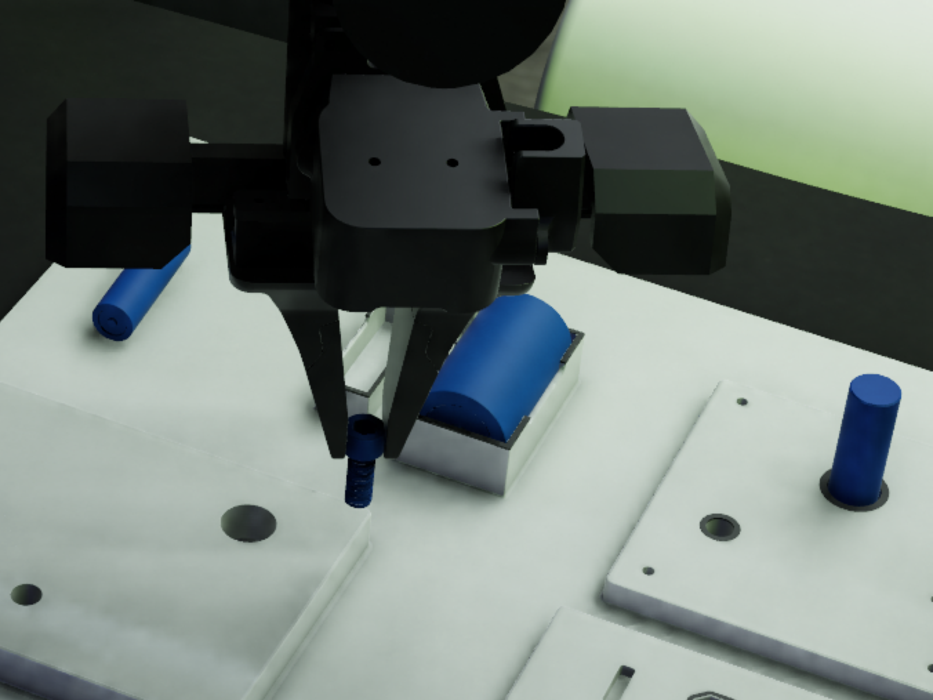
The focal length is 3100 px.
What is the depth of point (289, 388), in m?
1.005
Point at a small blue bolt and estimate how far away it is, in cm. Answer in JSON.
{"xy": [365, 454], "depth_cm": 89.6}
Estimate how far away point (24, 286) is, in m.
1.046
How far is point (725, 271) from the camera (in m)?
1.082
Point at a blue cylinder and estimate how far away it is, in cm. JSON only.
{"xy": [857, 430], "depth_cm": 95.0}
